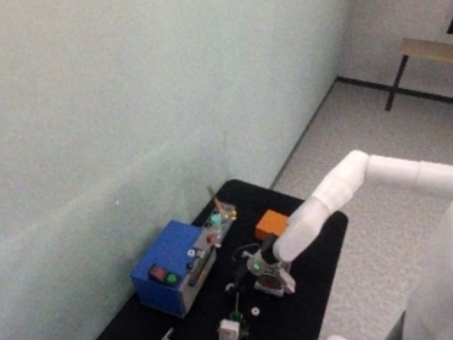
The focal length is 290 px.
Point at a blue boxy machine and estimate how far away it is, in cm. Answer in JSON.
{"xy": [174, 289], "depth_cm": 80.8}
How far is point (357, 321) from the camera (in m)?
1.679
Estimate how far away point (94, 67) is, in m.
0.604
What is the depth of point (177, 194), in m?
1.065
